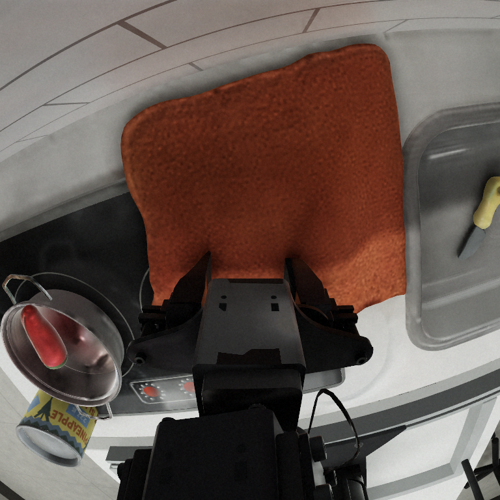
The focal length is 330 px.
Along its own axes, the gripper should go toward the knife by 7.2 inches to the right and 0.9 inches up.
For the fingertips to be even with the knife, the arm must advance 1.8 inches.
